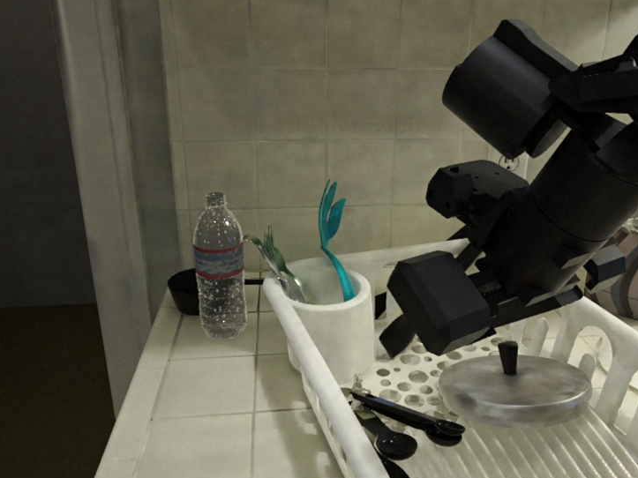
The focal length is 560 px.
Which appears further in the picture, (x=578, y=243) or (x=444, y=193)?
(x=444, y=193)

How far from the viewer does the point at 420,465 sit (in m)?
0.515

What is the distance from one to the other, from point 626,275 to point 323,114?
50.7 centimetres

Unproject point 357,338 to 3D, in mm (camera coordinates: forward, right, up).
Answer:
(641, 45, -113)

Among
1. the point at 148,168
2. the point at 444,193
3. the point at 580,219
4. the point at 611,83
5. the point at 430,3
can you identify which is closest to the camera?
the point at 611,83

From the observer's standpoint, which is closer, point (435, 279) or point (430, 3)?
point (435, 279)

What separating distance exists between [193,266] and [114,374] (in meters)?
0.247

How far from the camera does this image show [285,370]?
2.281 ft

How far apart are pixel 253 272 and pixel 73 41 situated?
1.428ft

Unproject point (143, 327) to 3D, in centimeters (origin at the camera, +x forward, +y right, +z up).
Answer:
(96.7, -29.4, -14.8)

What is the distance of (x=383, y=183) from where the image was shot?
2.999ft

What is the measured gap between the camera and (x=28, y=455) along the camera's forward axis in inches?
72.60

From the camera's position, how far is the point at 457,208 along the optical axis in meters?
0.371

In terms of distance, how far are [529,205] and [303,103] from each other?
0.576m

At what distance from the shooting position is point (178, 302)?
2.678 feet

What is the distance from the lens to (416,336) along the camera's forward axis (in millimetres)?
736

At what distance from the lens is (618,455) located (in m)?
0.532
